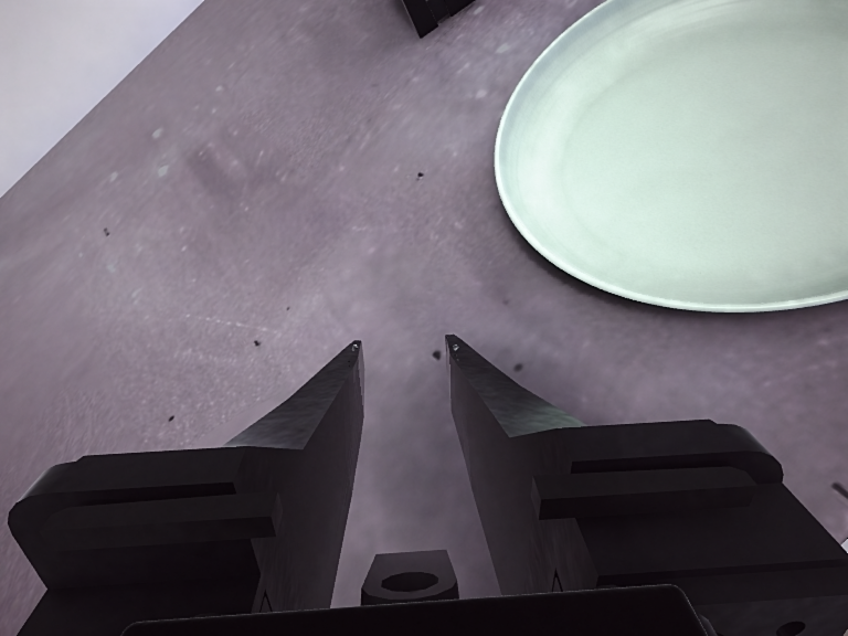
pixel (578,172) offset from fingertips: 9.1 centimetres to the right, 2.8 centimetres up, 12.7 centimetres forward
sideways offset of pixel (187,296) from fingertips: 15.6 centimetres to the left
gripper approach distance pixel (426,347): 8.7 centimetres
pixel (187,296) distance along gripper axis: 20.2 centimetres
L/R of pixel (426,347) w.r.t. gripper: right
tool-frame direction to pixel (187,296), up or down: down
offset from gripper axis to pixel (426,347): 1.1 centimetres to the right, 5.0 centimetres down
